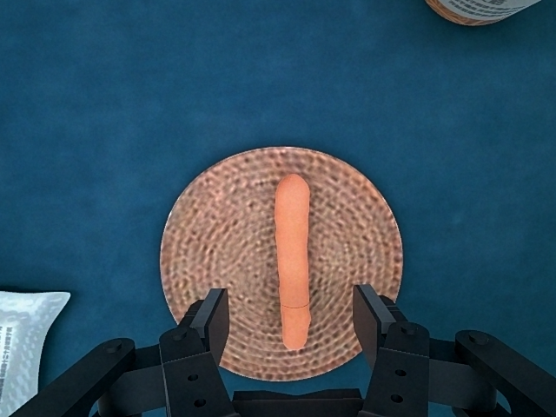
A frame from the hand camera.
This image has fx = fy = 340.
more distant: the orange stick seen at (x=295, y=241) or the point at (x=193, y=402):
The orange stick seen at (x=295, y=241)
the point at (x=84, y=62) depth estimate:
21.1 centimeters
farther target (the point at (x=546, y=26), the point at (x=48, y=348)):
The point at (x=48, y=348)
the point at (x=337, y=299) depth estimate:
22.5 centimeters
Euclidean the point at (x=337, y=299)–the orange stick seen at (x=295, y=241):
5.5 centimeters
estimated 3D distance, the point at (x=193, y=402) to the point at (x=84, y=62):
21.7 centimeters
